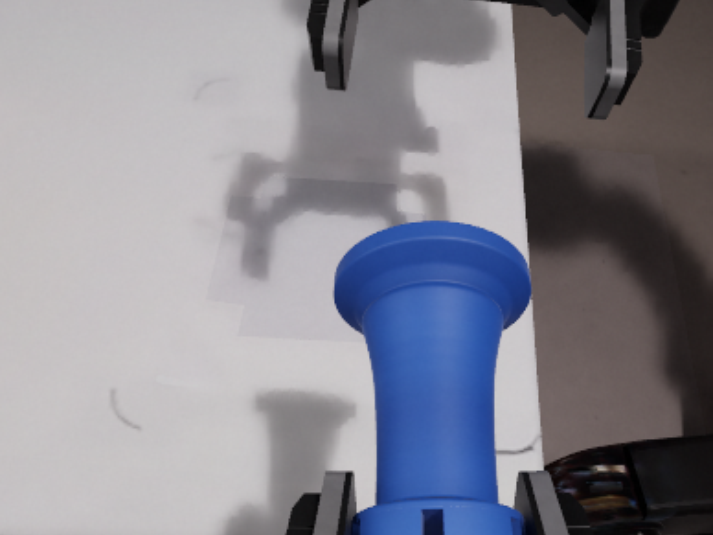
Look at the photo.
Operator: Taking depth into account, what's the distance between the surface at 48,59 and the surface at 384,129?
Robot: 0.299 m.
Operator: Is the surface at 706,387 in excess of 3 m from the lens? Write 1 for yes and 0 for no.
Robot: 0
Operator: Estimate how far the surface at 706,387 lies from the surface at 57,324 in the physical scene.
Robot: 1.253 m.
